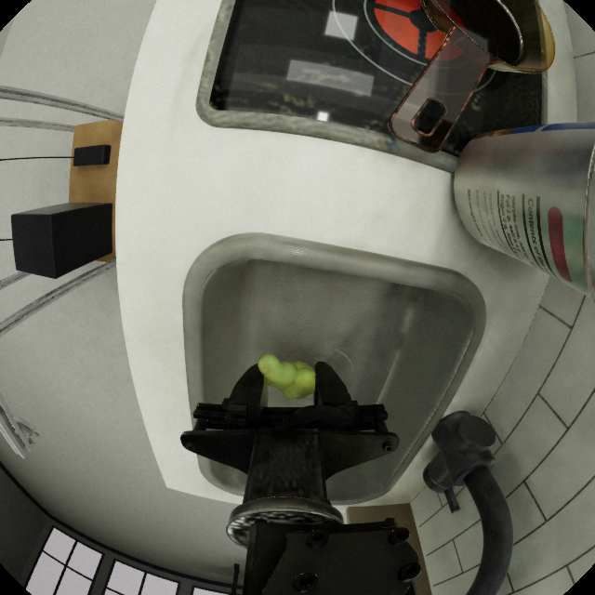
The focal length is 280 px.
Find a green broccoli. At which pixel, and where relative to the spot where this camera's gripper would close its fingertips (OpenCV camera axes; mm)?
(297, 380), offset (4, -5, -24)

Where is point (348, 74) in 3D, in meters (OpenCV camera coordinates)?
(0.023, -0.101, 0.095)

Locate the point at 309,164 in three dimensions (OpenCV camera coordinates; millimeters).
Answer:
(5, -61, 116)

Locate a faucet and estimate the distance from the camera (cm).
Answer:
(492, 515), 9.7 cm

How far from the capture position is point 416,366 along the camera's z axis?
0.19 m

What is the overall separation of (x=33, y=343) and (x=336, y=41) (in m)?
1.78

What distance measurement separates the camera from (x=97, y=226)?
2.038 ft

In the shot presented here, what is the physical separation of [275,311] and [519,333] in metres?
0.18

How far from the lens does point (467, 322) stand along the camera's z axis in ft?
0.48

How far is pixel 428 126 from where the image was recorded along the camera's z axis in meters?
0.10

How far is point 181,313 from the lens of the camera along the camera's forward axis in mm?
146

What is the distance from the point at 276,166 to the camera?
0.383 ft

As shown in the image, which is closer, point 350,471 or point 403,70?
point 403,70

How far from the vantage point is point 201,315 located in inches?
5.54

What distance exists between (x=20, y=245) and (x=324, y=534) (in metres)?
0.86

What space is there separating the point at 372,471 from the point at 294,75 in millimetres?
315

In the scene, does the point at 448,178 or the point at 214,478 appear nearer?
the point at 448,178

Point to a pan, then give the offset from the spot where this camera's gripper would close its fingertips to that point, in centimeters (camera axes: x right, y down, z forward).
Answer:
[453,78], offset (6.8, -14.1, -9.7)

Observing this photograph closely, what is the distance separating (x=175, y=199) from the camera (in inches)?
4.81

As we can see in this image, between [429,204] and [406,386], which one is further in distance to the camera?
[406,386]
